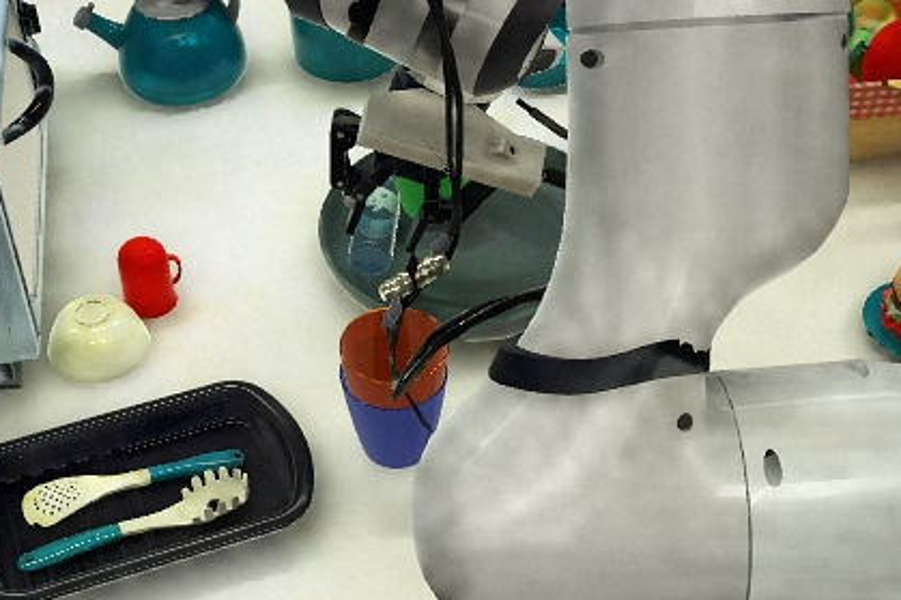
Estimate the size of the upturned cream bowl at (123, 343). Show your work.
Actual size ≈ 7.7 cm
Edges: (49, 338), (150, 338)
Size in pixels = 150 - 49 = 101 px
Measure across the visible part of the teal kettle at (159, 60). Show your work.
Actual size ≈ 7.5 cm
Edges: (159, 21), (161, 105)
Size in pixels = √((161 - 159)² + (105 - 21)²) = 84 px
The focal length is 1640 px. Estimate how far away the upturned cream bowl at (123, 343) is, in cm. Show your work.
Depth = focal length × actual size / size in pixels = 1640 × 7.7 / 101 = 125.0 cm
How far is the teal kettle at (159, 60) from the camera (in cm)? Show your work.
Depth = focal length × actual size / size in pixels = 1640 × 7.5 / 84 = 146.4 cm
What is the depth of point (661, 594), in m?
0.640
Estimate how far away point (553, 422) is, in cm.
62.9
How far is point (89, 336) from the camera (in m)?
1.266
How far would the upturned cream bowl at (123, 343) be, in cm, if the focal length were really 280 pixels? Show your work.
Depth = focal length × actual size / size in pixels = 280 × 7.7 / 101 = 21.3 cm
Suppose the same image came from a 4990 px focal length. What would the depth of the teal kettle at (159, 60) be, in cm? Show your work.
Depth = focal length × actual size / size in pixels = 4990 × 7.5 / 84 = 445.5 cm
